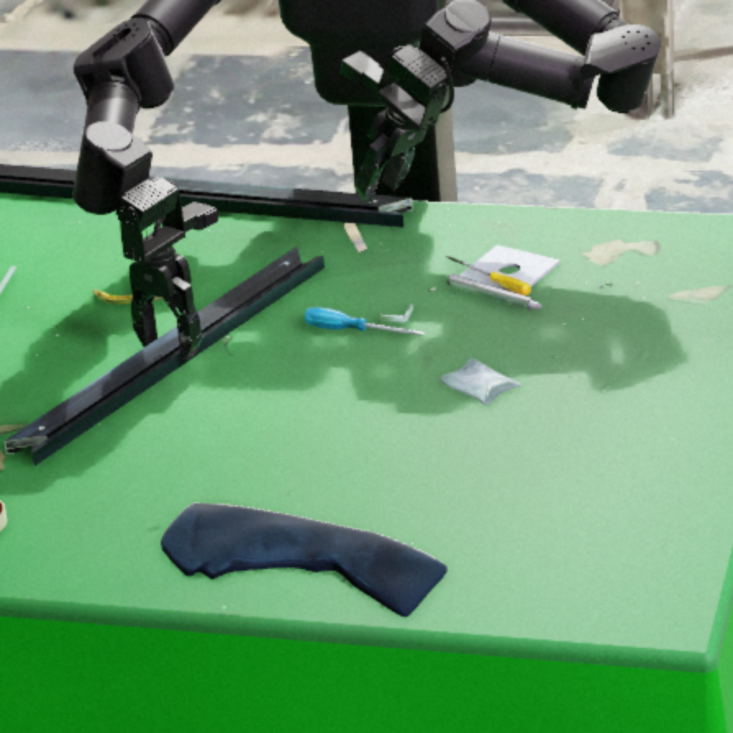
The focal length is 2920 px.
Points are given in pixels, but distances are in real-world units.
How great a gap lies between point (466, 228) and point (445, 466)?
0.722 m

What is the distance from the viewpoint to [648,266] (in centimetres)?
456.0

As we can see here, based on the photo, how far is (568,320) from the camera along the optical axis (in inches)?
174.48

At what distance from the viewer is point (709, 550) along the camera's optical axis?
152.16 inches

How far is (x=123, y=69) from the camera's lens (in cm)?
442.8

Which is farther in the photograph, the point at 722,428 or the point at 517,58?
the point at 517,58

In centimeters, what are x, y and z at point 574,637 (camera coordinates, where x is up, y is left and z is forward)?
(-34.4, -26.5, 371.9)

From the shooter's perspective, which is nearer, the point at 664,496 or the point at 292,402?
the point at 664,496

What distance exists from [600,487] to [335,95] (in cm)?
101.4

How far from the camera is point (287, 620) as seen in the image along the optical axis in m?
3.804

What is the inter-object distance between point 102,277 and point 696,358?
0.990m

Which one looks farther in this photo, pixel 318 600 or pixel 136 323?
pixel 136 323

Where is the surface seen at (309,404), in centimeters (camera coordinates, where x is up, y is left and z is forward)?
(-5.5, 8.4, 427.8)

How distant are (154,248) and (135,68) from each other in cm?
32.3

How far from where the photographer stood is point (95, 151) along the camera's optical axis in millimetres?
4256

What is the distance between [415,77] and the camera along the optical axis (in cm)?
436.9

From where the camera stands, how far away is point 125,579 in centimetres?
391.7
